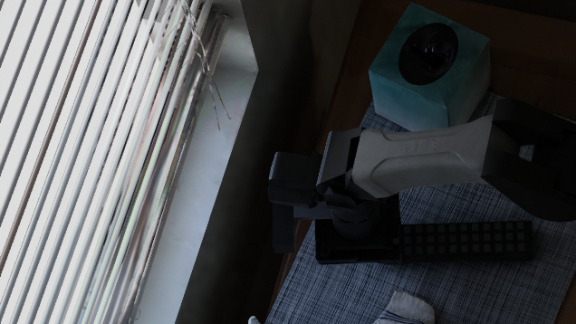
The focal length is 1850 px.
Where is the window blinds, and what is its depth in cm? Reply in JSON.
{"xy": [157, 170], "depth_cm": 210.3}
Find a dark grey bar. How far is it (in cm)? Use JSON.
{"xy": [477, 243], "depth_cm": 228.1}
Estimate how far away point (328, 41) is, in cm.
267.8
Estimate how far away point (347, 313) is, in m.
2.29
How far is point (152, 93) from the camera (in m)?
2.01
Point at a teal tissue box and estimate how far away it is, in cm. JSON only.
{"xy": [434, 48], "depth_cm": 227.9}
